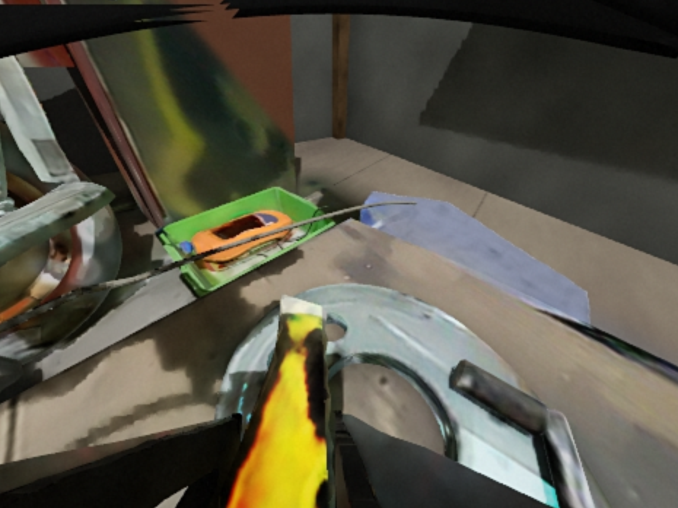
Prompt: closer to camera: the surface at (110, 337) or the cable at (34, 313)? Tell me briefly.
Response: It's the cable at (34, 313).

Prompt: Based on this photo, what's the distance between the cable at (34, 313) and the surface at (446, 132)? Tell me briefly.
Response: Best guess: 123.2 cm.

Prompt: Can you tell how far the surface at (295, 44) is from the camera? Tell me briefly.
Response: I'd say 113.6 cm.

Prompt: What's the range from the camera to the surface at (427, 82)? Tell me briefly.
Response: That's 96.7 cm.

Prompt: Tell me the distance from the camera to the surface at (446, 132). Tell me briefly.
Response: The surface at (446, 132) sits about 98.5 cm away.

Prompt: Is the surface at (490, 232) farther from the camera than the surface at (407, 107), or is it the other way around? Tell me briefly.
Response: The surface at (407, 107) is the farther one.

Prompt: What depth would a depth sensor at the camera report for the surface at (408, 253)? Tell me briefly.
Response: 24.8 cm from the camera.

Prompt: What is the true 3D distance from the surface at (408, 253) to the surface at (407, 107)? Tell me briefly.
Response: Estimated: 114.3 cm.

